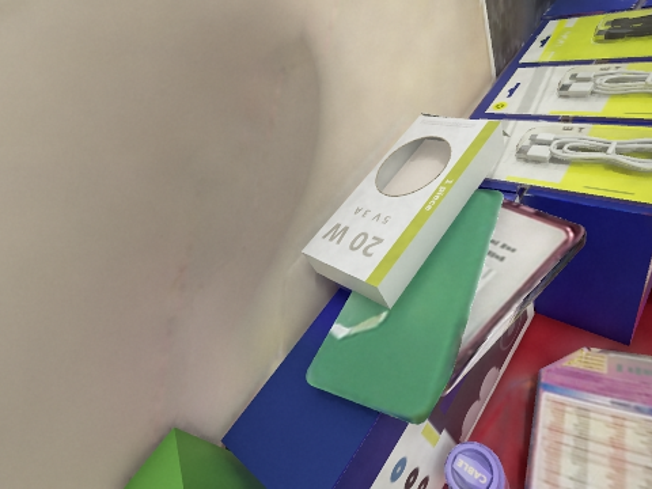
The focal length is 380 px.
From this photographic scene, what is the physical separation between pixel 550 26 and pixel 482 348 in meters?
0.448

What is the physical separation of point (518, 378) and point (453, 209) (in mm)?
260

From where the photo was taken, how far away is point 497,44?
0.478 meters

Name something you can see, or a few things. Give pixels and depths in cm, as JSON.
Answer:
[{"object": "white charger box", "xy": [356, 254], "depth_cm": 26.9}, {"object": "green rounded slab", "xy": [400, 376], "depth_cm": 22.8}]

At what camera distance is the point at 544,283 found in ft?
0.819

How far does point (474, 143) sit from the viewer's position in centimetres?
28.9

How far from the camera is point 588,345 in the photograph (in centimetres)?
40.9

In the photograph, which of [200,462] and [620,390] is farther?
[620,390]

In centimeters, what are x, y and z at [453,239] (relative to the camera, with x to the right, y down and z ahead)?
(9.4, -0.3, 27.4)

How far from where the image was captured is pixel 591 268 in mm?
337

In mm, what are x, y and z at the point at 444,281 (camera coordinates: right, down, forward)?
(82, 26, 255)

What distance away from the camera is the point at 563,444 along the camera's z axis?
0.338 meters

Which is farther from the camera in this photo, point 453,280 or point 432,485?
point 432,485

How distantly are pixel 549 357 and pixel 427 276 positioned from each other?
0.264 metres

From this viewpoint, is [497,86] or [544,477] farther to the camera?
[497,86]

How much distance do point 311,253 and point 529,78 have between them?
335mm

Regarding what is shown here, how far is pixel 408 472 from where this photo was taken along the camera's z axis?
317 millimetres

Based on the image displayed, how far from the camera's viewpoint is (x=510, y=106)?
40.0 centimetres
